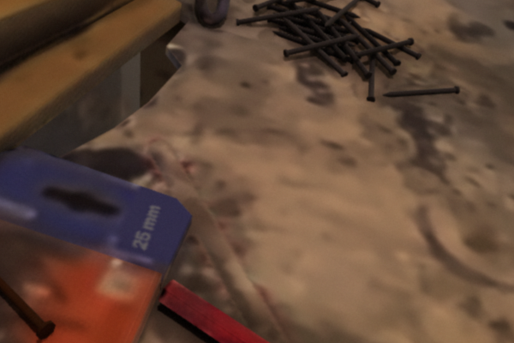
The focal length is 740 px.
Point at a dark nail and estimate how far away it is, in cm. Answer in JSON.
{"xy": [310, 9], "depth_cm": 32.2}
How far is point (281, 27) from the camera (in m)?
0.325
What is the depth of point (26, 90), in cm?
26.1
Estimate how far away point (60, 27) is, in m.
0.291
